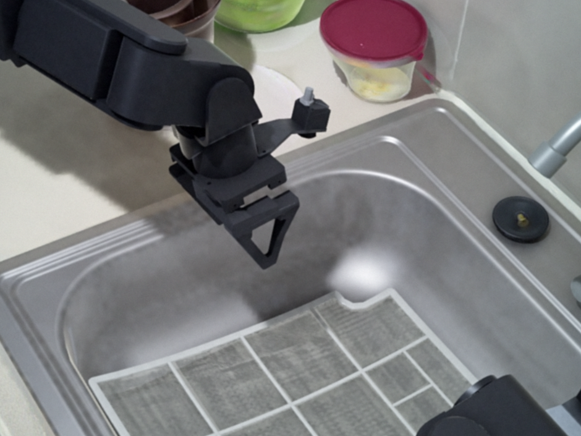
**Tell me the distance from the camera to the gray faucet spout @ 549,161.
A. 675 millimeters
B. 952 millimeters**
B. 952 millimeters

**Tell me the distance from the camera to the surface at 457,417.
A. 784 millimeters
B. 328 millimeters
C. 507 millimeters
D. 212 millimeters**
A. 784 millimeters

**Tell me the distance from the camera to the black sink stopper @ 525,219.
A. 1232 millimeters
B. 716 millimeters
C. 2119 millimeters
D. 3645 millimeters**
A. 1232 millimeters

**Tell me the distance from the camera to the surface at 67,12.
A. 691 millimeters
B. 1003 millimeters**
B. 1003 millimeters

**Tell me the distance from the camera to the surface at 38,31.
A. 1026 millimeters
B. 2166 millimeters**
A. 1026 millimeters

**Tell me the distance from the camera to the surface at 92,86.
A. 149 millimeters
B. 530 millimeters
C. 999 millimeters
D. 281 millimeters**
C. 999 millimeters

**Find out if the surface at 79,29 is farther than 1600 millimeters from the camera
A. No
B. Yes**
A. No

